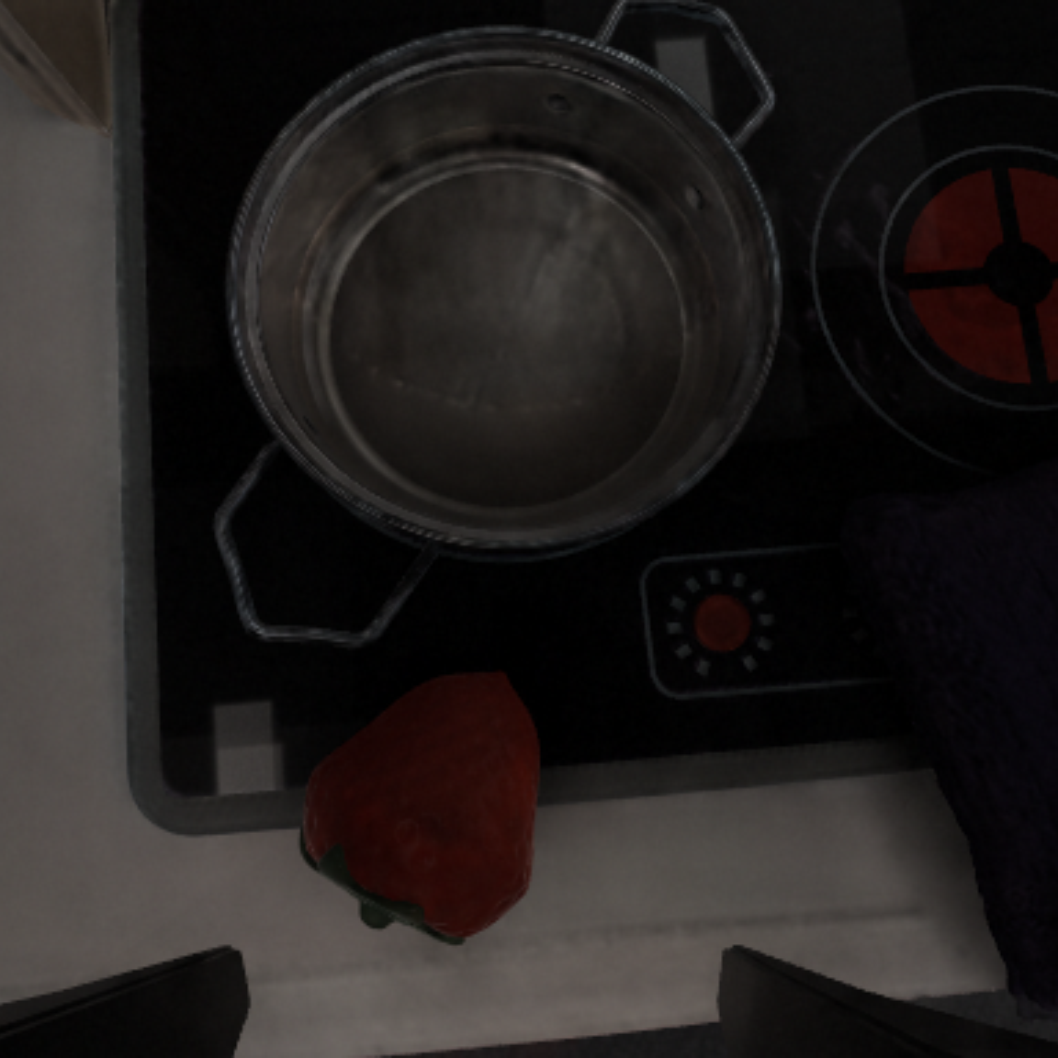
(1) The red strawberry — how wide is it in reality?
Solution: ~39 mm
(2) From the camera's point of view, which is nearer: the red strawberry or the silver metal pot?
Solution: The red strawberry
